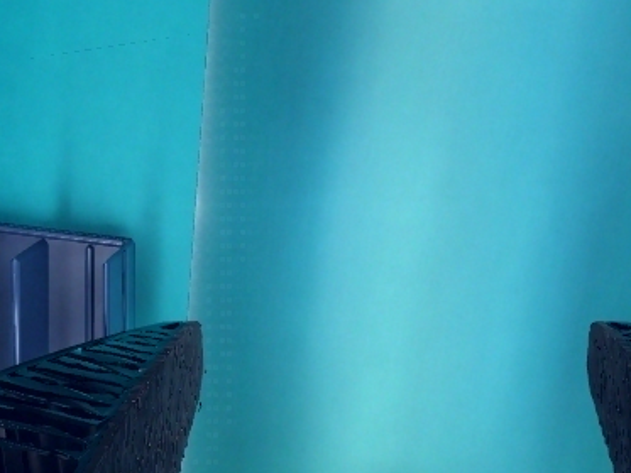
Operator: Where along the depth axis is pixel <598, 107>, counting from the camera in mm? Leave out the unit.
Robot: 236
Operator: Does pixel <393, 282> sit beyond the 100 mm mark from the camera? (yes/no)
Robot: yes
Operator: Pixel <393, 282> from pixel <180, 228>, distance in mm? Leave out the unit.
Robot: 51
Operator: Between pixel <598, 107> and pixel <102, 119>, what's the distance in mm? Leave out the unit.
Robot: 109
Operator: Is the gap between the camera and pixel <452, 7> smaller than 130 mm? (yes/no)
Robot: no
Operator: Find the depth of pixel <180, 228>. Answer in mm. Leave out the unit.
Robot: 253
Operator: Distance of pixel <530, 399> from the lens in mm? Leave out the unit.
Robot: 264
